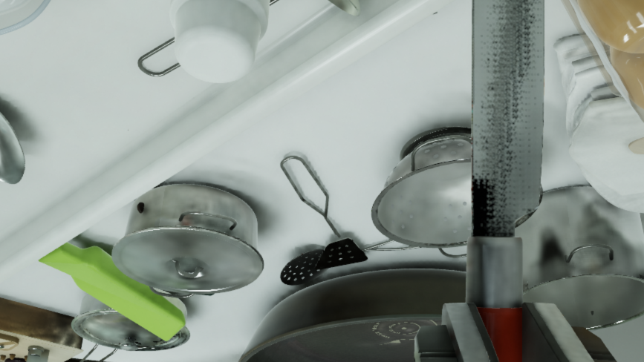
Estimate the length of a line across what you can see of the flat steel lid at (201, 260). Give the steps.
True span ≈ 9.9 cm
Edges: (111, 256), (262, 264)
Apparent span = √((262 − 111)² + (264 − 256)²) = 151 px
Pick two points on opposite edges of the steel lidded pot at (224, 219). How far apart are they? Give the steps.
True span ≈ 8.4 cm
Edges: (133, 202), (257, 234)
Apparent span = √((257 − 133)² + (234 − 202)²) = 128 px
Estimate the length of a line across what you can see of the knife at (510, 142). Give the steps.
True span ≈ 1.6 cm
Edges: (471, 142), (542, 143)
Apparent span = √((542 − 471)² + (143 − 142)²) = 71 px
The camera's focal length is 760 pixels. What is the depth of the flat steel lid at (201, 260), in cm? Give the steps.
Distance = focal length × true span / apparent span = 760 × 9.9 / 151 = 49.8 cm
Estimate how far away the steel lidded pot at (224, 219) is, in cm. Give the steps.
Distance = focal length × true span / apparent span = 760 × 8.4 / 128 = 49.9 cm
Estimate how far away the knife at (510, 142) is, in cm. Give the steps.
Distance = focal length × true span / apparent span = 760 × 1.6 / 71 = 17.1 cm
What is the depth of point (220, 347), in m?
0.772
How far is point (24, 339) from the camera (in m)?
0.674
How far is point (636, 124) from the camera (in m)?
0.385
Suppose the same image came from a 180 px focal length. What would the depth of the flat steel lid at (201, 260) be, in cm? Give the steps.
Distance = focal length × true span / apparent span = 180 × 9.9 / 151 = 11.8 cm
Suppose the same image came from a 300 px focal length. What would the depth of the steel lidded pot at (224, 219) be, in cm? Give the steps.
Distance = focal length × true span / apparent span = 300 × 8.4 / 128 = 19.7 cm
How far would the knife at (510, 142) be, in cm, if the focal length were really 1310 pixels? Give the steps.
Distance = focal length × true span / apparent span = 1310 × 1.6 / 71 = 29.5 cm
